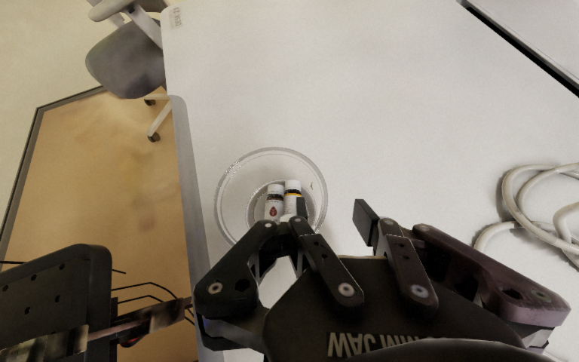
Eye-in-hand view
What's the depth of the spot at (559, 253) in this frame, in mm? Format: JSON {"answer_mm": 212}
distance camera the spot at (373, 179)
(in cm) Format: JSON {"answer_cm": 26.8}
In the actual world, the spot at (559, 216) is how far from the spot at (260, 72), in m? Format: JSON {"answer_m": 0.441}
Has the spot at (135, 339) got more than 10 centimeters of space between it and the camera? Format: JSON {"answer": true}
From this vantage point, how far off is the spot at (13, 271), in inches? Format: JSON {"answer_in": 8.6}
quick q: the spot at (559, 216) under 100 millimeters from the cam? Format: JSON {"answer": false}
